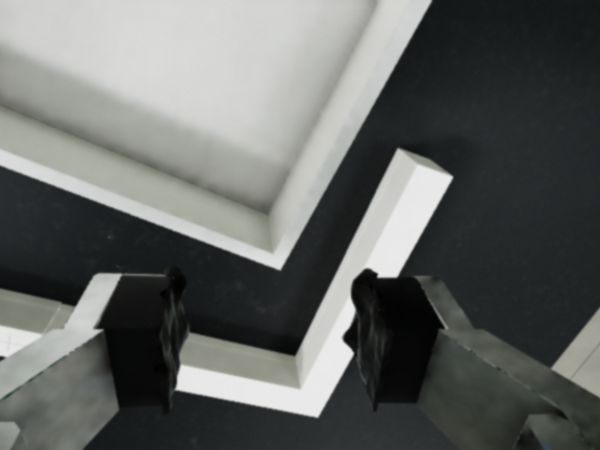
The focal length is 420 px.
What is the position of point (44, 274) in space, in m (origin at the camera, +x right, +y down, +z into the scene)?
(-0.146, 0.028, 0.233)

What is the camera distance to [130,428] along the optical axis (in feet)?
0.965

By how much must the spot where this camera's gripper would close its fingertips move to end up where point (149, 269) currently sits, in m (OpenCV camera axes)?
(-0.081, 0.010, 0.154)

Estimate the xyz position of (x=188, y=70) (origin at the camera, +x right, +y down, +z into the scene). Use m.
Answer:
(-0.029, -0.040, 0.108)

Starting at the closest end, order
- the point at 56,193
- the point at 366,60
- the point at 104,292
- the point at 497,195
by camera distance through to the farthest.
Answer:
the point at 104,292
the point at 366,60
the point at 56,193
the point at 497,195

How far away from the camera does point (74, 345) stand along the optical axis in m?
0.059

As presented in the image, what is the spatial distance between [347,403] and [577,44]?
10.21 inches

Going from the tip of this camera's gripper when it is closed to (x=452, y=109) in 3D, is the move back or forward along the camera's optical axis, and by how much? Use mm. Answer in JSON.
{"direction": "forward", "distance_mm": 137}

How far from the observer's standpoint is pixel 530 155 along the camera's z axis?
0.240 metres

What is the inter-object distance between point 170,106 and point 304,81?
0.037m

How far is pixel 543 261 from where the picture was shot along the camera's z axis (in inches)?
10.79

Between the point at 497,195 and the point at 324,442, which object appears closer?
the point at 497,195

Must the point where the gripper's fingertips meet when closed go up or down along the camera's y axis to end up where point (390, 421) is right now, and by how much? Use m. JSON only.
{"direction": "down", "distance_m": 0.133}

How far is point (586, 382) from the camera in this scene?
1.465 meters

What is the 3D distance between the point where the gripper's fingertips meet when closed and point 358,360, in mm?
21

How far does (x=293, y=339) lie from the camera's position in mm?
276

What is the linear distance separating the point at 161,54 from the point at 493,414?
104mm

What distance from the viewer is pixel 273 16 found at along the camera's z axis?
106 millimetres

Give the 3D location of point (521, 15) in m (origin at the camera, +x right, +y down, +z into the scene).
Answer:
(0.105, -0.100, 0.207)

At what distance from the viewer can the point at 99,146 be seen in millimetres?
113

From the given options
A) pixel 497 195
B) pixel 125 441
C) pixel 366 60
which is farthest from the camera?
pixel 125 441

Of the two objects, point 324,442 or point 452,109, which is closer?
point 452,109

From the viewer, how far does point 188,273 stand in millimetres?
245

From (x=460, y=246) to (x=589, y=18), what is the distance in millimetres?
130

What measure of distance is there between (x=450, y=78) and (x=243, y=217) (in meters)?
0.150

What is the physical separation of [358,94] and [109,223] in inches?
6.98

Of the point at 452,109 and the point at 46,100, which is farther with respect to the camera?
the point at 452,109
